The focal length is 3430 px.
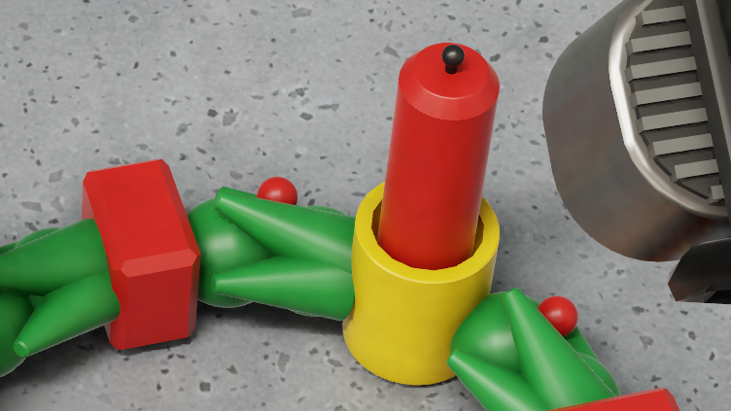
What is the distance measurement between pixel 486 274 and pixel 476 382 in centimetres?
1.8

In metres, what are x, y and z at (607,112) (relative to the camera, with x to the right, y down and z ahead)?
(0.023, -0.009, 0.320)

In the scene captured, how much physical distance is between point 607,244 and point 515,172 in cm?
27.8

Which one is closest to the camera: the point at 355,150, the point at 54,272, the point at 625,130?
the point at 625,130

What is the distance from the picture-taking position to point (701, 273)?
12.16 inches

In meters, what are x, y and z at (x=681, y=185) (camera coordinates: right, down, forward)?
(0.029, -0.002, 0.316)

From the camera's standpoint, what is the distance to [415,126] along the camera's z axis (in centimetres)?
53.9

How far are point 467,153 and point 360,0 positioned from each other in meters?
0.10

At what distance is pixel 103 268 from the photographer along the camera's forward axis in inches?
22.33

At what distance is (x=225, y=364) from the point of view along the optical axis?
0.58 m

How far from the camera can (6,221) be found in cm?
59.8

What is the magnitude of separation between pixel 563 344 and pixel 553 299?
1.0cm

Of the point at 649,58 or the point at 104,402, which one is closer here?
the point at 649,58

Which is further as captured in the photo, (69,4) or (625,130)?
(69,4)

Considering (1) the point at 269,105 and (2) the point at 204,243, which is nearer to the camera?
(2) the point at 204,243

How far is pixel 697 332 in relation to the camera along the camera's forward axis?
594mm

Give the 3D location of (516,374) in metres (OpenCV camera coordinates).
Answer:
(0.025, 0.028, 0.561)

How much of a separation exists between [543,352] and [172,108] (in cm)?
9.7

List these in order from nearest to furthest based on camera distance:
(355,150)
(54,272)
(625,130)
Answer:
(625,130), (54,272), (355,150)

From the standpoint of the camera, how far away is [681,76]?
31.8 cm

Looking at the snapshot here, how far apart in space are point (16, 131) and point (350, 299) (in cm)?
7.7

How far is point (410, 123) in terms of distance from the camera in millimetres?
540

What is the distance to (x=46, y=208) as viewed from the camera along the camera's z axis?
0.60m
